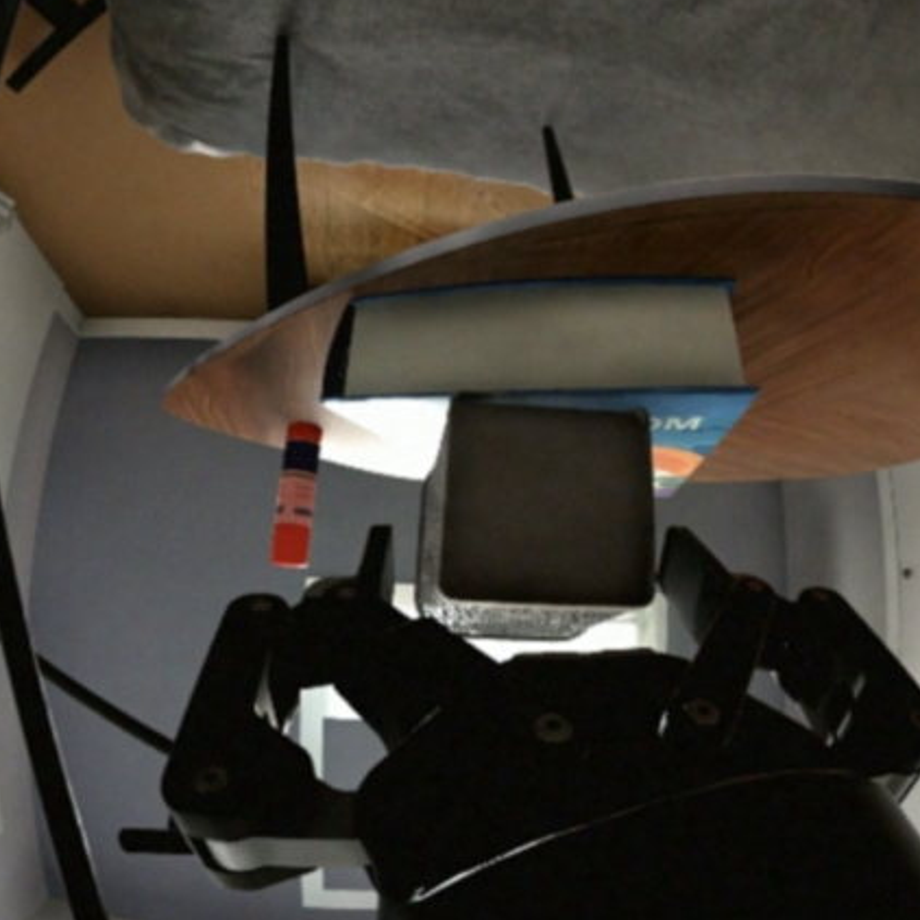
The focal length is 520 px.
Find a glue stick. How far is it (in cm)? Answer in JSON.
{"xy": [297, 515], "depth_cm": 36.0}
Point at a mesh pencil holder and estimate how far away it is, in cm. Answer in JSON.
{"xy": [583, 502], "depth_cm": 18.0}
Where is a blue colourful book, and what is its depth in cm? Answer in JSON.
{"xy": [659, 365], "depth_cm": 17.3}
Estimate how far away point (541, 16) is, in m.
0.382
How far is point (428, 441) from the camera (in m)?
0.263
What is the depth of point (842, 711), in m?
0.094
